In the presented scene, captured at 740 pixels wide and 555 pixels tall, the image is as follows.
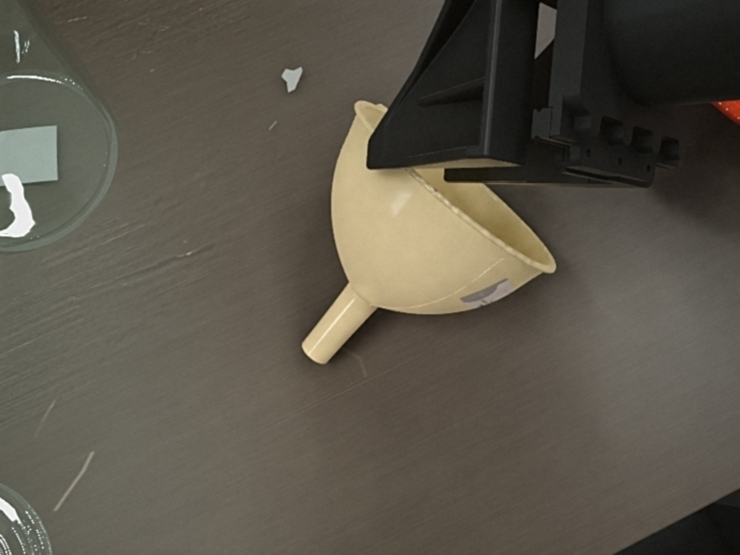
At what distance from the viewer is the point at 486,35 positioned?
25.2 centimetres

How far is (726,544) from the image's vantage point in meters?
0.929

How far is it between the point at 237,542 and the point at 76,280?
16.0 cm

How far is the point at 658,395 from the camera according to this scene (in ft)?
1.257

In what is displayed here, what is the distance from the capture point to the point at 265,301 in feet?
1.303

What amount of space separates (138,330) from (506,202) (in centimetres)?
20.6

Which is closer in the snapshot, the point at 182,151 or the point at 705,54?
the point at 705,54

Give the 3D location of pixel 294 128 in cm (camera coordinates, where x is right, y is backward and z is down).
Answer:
(-4.2, -41.9, -8.3)

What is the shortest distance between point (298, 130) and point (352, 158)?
10.5 centimetres

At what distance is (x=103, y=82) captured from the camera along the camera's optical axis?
16.79 inches

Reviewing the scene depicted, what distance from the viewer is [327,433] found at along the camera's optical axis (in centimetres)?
38.2

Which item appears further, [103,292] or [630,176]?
[103,292]

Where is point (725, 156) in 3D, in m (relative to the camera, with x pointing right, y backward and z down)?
(0.193, -0.411, -0.066)

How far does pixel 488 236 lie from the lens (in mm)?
297

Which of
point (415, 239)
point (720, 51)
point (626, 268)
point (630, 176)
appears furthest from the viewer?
point (626, 268)

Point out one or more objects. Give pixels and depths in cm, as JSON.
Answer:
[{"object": "funnel", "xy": [468, 263], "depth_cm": 30.9}]

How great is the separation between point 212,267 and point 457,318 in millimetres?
132

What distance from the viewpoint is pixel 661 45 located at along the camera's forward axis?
8.48 inches
